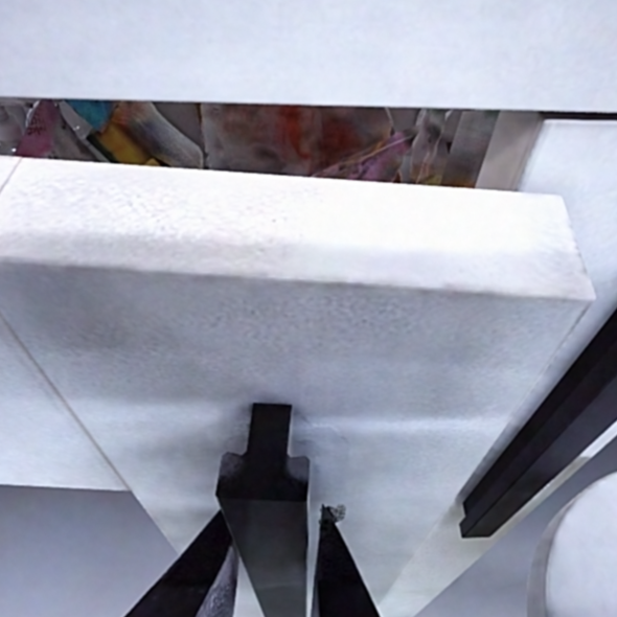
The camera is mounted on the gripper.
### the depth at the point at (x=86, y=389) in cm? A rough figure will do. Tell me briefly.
Approximately 8 cm.

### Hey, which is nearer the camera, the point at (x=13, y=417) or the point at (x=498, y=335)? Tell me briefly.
The nearer one is the point at (x=498, y=335).

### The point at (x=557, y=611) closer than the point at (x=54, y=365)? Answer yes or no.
No.

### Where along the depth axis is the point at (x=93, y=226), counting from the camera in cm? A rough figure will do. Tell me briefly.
Estimated at 6 cm.

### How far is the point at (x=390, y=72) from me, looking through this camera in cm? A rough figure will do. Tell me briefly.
Somewhere near 7 cm.

